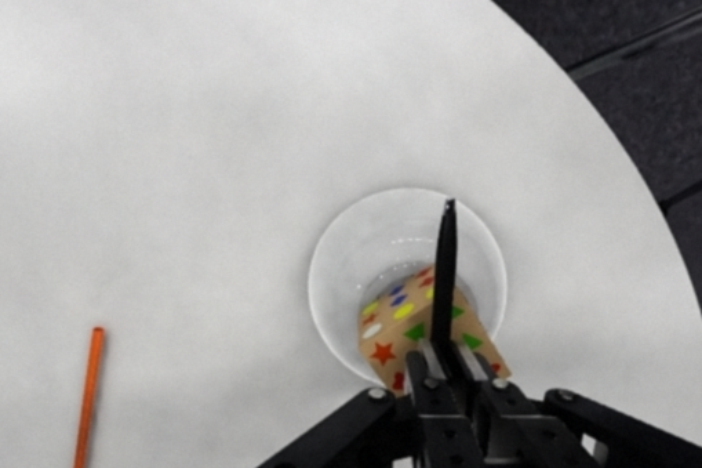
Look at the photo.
(1) Which way is the orange stick located at <90, 380> from the fingertips, left or right, and how far, in cm?
Solution: 26.3 left
(2) If the end effector travels 21 centimetres straight along where it's pointed, does it stop short of the orange stick located at <90, 380>? Return a boolean.
Solution: False
(3) Gripper-frame vertical error to the orange stick located at <90, 380>, in cm?
Solution: 8.4 down
